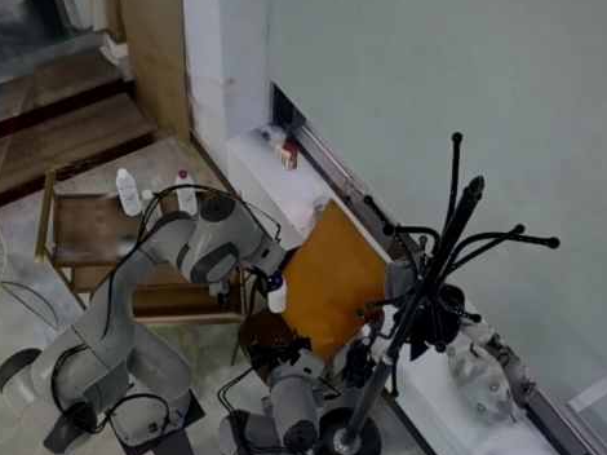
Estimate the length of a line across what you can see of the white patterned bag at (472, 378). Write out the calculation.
Physical size ≈ 18.9 cm
Edges: (453, 380), (504, 375)
Size in the image = √((504 - 453)² + (380 - 375)²) = 51 px
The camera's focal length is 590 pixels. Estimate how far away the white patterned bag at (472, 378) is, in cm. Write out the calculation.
Distance = focal length · physical size / size in the image = 590 · 18.9 / 51 = 218.6 cm
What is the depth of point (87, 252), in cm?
211.5
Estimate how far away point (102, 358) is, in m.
1.039
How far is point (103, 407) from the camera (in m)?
1.250
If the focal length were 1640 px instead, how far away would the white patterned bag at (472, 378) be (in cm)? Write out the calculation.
Distance = focal length · physical size / size in the image = 1640 · 18.9 / 51 = 607.8 cm
